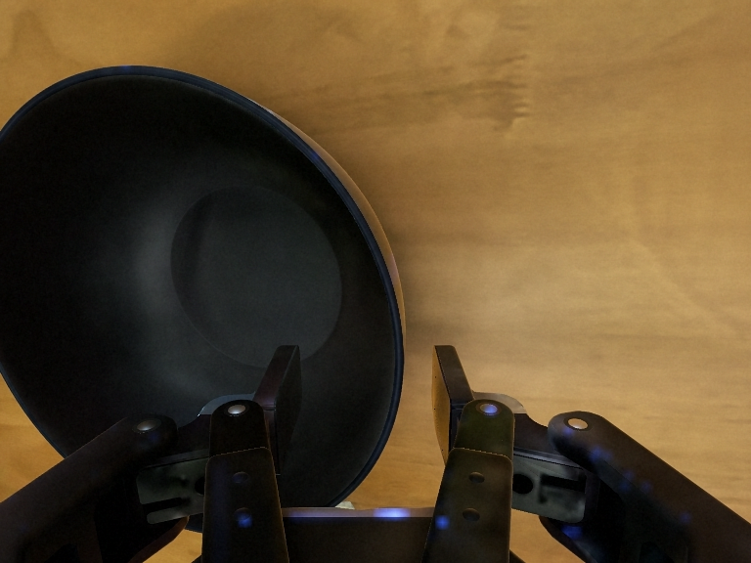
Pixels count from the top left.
pixel (342, 277) vertical misalignment, end effector frame (metres) = 0.016 up
left-right and up-down from the tool axis to pixel (619, 263) (metres) = 0.094 to the right; 0.028 up
L/R of pixel (687, 324) w.r.t. gripper = right
pixel (342, 277) depth along approach from the gripper tips (metres) = 0.057
pixel (342, 277) L/R of the fingertips = left
pixel (687, 324) observed depth (metres) = 0.182
